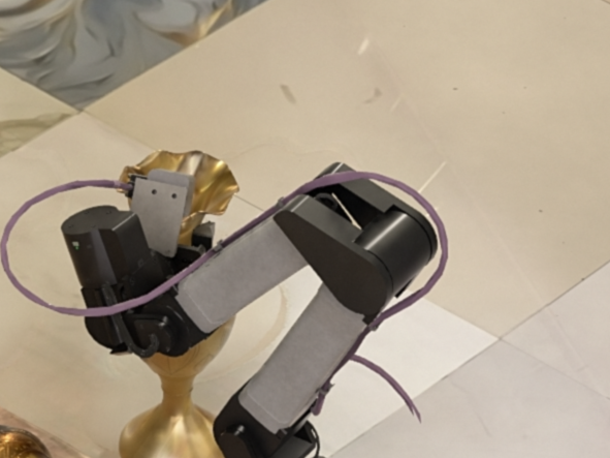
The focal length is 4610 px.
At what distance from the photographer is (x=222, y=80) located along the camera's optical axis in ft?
17.255

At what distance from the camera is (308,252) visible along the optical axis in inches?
160.67

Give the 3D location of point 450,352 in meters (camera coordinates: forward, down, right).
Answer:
(4.869, 0.130, 0.154)

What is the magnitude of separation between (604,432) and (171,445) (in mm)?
486

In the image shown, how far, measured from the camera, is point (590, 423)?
478.3 centimetres

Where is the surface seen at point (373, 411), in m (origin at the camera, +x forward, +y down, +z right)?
(4.780, 0.190, 0.071)

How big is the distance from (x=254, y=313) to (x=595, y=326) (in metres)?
0.364

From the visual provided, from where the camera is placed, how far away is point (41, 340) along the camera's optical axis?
4.850 metres

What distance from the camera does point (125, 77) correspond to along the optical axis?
525.5 cm

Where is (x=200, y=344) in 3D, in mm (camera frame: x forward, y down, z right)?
(4471, 112, -101)

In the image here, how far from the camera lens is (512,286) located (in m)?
4.968

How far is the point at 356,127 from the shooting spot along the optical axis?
519.6cm

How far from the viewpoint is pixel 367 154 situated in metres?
5.155

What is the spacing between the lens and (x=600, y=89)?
528.2cm
